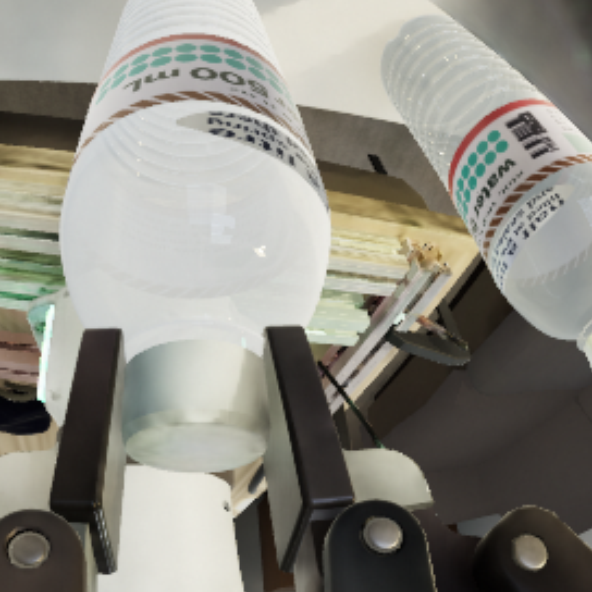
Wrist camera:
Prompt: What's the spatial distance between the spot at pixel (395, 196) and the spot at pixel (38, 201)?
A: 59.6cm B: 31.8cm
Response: B: 31.8cm

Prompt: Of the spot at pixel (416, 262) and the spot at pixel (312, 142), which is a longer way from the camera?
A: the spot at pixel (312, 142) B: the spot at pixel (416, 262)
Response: A: the spot at pixel (312, 142)

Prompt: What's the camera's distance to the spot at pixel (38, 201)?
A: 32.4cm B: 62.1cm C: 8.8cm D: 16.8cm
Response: A: 32.4cm

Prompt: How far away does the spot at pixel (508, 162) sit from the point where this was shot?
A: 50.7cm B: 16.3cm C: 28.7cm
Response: B: 16.3cm

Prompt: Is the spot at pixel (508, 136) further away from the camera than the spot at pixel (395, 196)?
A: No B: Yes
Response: A: No

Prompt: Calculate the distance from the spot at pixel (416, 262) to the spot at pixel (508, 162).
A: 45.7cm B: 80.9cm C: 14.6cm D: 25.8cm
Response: D: 25.8cm

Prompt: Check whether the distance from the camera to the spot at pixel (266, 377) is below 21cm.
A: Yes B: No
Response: A: Yes

